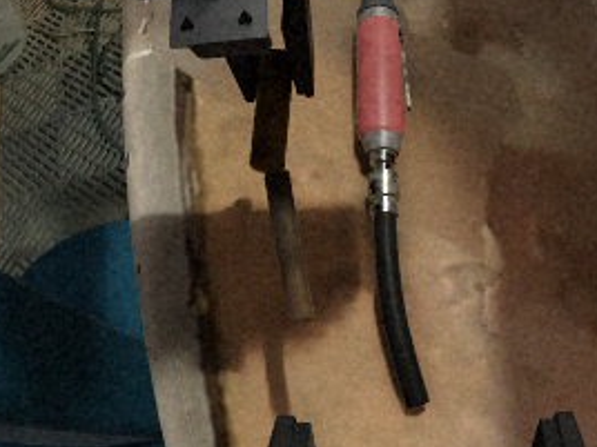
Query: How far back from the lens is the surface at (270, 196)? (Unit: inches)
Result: 8.2
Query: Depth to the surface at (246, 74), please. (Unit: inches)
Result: 8.7
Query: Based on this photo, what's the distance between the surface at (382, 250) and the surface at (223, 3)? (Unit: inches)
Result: 6.5
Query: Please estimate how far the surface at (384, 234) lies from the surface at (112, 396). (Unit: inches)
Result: 18.5
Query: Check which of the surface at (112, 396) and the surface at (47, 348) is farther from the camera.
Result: surface at (112, 396)
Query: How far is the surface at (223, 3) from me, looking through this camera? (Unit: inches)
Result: 5.6
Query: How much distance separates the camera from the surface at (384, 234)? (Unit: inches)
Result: 11.0
